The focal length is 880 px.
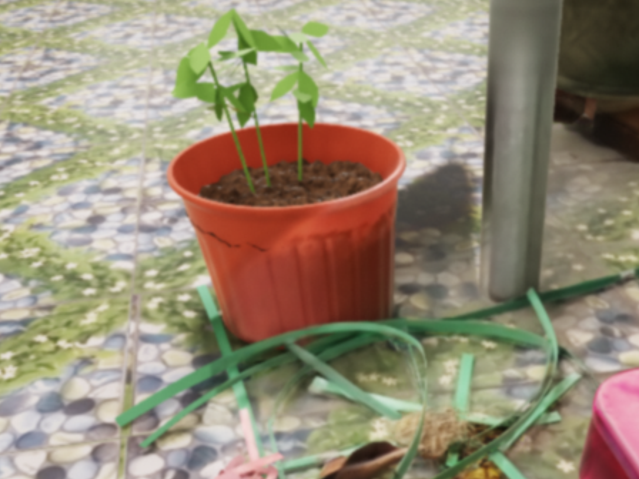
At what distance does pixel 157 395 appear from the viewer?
1220mm

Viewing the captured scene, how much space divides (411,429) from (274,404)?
0.687 ft

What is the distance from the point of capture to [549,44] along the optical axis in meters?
1.25

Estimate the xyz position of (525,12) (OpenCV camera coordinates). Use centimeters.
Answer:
(28.1, -30.5, 122.8)

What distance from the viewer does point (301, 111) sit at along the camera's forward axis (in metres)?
1.38

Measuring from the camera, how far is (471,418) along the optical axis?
114.6 centimetres

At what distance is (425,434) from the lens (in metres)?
1.09

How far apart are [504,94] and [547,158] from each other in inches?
4.98

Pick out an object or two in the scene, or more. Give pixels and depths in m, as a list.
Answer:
- green strap (159, 395): 1.221 m
- orange plant pot (277, 220): 1.186 m

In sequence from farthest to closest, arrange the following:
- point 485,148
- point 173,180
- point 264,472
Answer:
point 485,148
point 173,180
point 264,472

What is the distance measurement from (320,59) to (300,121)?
99 mm

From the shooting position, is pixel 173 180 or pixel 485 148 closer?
pixel 173 180

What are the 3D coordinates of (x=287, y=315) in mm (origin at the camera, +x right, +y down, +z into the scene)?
(-46, 113, 1281)

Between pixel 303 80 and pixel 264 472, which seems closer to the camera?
pixel 264 472

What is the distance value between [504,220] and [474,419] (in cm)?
35.8

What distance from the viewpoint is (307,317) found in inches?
50.50

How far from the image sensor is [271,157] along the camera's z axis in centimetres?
148.4

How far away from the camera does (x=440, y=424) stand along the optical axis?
1086mm
